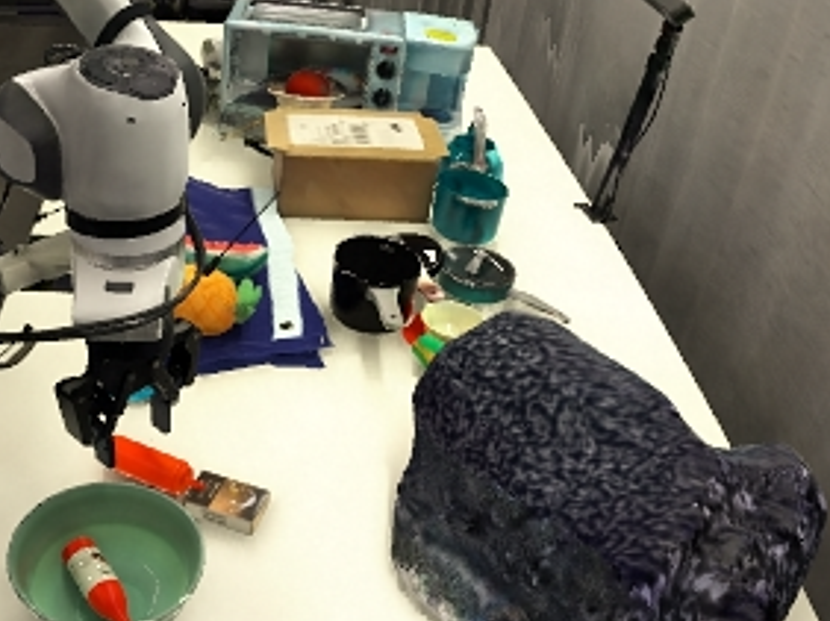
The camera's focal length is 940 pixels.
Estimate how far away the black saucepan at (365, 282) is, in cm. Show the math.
Physical size ≈ 10.5 cm
Opposite edges: (332, 276), (414, 293)
Apparent size = √((414 − 332)² + (293 − 276)²) = 84 px
Distance from the camera = focal length × physical size / apparent size = 940 × 10.5 / 84 = 117.5 cm
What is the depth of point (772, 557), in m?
0.81
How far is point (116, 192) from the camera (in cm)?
60.7
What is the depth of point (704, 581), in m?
0.78
